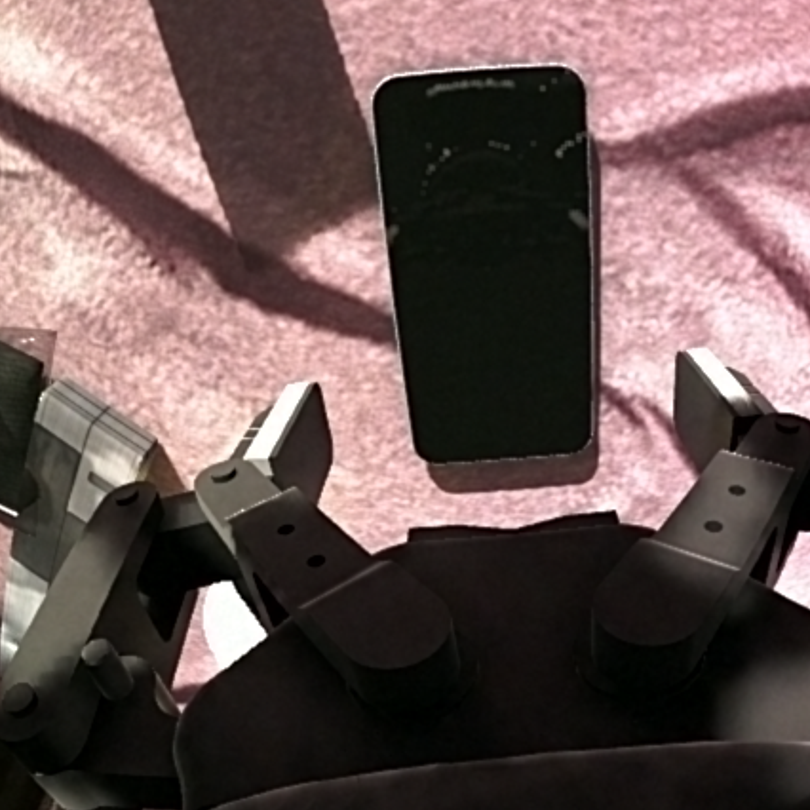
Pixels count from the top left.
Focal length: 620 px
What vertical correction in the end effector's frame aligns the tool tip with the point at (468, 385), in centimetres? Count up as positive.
-3.1
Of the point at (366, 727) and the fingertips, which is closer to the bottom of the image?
the point at (366, 727)
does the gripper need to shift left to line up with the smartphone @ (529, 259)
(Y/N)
N
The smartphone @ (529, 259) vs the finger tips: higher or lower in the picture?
higher
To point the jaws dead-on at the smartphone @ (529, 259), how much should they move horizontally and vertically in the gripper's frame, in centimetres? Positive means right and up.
[1.3, 1.7]
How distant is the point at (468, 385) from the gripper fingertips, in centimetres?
7.8
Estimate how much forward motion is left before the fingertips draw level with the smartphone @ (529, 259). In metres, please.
0.071
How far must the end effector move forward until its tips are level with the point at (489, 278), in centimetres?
7.1
